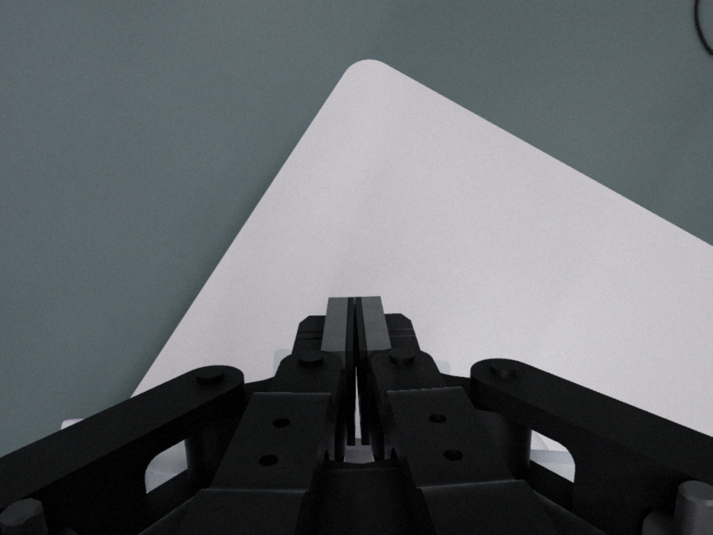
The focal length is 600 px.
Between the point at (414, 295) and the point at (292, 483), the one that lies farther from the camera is the point at (414, 295).
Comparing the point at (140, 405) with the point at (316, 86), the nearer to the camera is the point at (140, 405).
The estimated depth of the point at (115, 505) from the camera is 9.0cm.
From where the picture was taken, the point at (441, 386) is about 10.5cm away.
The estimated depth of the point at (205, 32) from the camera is 153.3cm.
